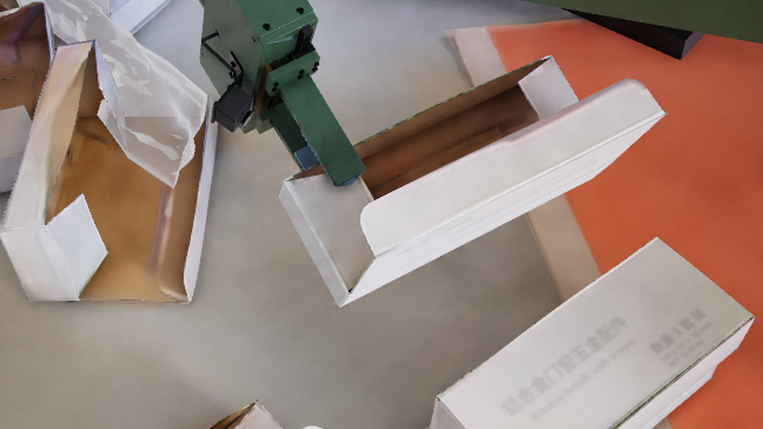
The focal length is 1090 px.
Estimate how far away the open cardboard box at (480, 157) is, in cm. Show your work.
True span: about 23.9 cm
Endpoints: (306, 246), (635, 78)
Span in pixels = sqrt((635 - 306)^2 + (246 - 78)^2) = 369 px
Distance from the camera = focal length * true span / span in pixels = 1090 * 23.9 / 369 = 70.6 cm
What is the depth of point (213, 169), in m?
0.993
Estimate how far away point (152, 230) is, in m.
0.946
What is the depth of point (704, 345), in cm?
74.4
